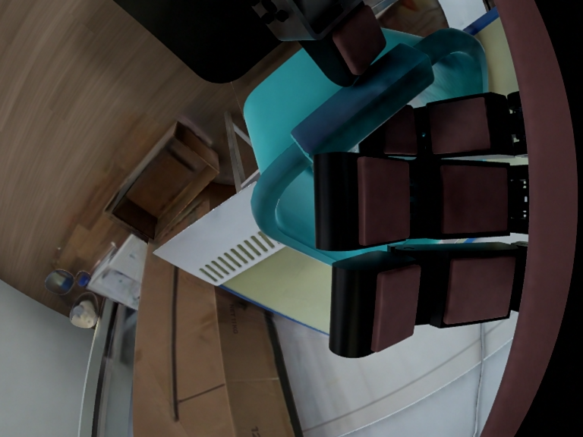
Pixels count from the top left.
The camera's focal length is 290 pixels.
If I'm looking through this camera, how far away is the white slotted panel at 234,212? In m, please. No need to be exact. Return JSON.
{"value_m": 0.36}
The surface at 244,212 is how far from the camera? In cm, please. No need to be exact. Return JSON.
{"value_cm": 37}
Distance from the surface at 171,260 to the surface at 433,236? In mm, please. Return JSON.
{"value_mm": 374}
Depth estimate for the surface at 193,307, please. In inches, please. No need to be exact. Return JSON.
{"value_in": 28}
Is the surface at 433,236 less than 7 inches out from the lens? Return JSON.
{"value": true}
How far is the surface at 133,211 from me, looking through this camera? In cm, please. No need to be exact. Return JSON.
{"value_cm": 106}
